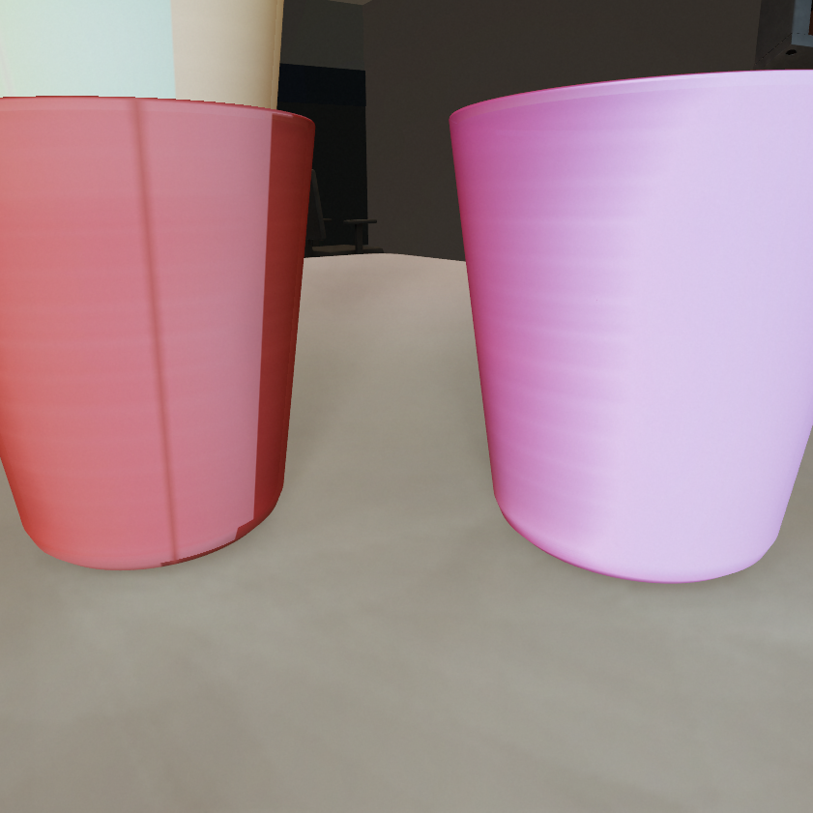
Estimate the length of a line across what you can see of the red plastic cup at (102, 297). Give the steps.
Actual size ~ 8.1 cm
Endpoints: (102, 96), (102, 569)
Size in pixels = 569 - 96 = 473 px
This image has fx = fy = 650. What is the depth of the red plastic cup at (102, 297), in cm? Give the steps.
Distance = focal length * actual size / size in pixels = 650 * 8.1 / 473 = 11.1 cm
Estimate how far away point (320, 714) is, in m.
0.090
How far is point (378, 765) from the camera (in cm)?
8.2
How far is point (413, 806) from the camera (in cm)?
7.6
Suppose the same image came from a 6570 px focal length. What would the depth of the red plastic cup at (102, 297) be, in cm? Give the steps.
Distance = focal length * actual size / size in pixels = 6570 * 8.1 / 473 = 112.5 cm
